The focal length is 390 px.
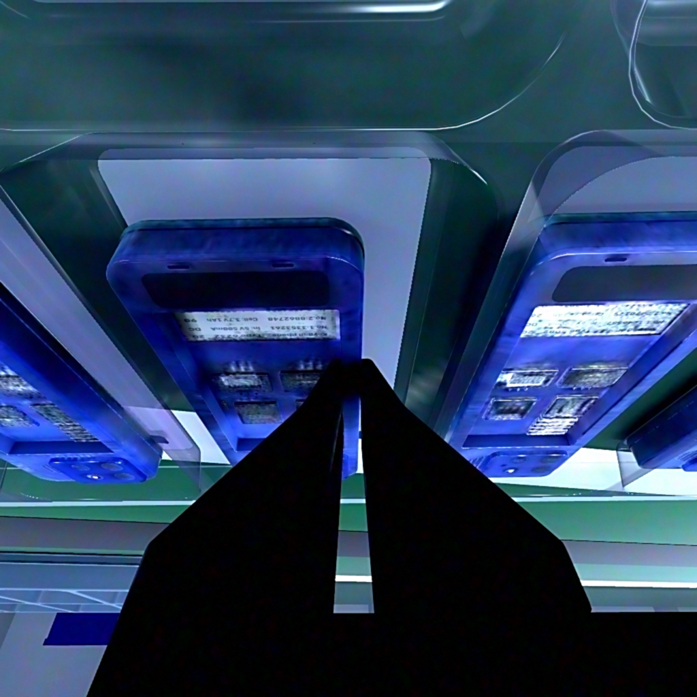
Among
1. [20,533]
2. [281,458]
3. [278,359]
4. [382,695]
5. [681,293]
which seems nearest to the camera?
[382,695]

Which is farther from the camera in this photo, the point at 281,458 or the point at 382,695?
the point at 281,458

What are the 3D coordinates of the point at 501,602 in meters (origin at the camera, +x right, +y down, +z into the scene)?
(0.016, 0.027, 0.041)

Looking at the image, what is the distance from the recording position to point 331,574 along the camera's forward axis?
0.291 feet

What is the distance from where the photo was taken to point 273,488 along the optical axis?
5.6cm

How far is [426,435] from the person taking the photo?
0.229ft

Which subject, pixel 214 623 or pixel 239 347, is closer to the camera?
pixel 214 623

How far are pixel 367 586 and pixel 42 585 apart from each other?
0.451 meters

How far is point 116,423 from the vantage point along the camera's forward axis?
0.146 metres

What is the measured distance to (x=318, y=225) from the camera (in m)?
0.082

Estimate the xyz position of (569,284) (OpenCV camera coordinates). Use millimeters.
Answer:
(47, -14, 84)

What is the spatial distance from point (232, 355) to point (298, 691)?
0.086 metres

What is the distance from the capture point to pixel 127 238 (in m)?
0.081

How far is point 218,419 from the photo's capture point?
0.438ft

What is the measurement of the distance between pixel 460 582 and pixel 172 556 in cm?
3.2

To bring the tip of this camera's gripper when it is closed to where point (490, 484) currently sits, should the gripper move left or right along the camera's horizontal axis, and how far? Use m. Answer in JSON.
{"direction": "right", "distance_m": 0.019}

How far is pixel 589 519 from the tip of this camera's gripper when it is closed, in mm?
297

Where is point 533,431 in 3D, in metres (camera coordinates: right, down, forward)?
(0.073, 0.033, 0.153)

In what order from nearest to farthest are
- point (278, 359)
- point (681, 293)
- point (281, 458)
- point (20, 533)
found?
point (281, 458) → point (681, 293) → point (278, 359) → point (20, 533)

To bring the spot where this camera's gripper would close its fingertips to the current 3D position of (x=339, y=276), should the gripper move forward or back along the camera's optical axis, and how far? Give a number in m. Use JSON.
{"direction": "back", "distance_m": 0.038}

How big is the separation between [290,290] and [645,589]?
3.134 ft

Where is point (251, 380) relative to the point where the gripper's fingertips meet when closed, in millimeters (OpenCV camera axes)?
(-31, 2, 1)

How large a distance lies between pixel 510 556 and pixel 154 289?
0.262 feet

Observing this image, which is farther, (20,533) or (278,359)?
(20,533)

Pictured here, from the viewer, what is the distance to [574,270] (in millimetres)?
81

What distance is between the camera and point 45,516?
0.939 ft

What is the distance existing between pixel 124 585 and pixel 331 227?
46.5cm
